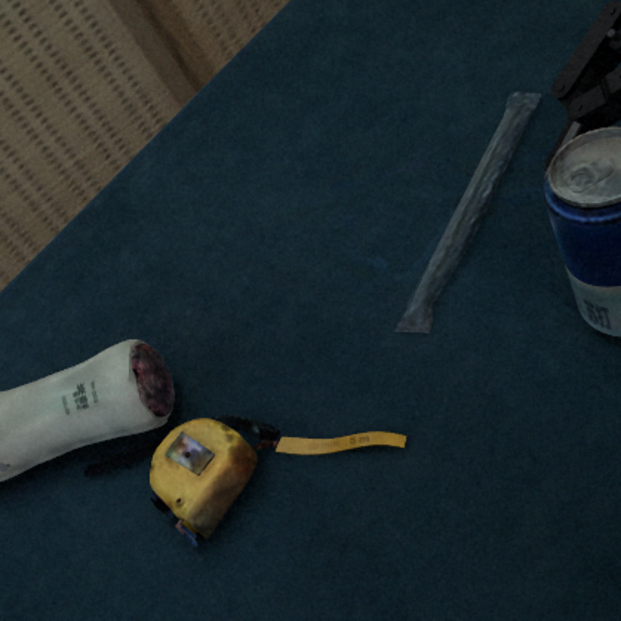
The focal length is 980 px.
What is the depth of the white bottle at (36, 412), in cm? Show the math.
True size ≈ 5.5 cm
Endpoints: (27, 384), (52, 457)
Size in pixels = √((52 − 27)² + (457 − 384)²) = 77 px
Depth = focal length × true size / size in pixels = 980 × 5.5 / 77 = 70.0 cm
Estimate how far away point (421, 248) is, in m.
0.687
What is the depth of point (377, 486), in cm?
58.7
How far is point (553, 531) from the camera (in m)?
0.519
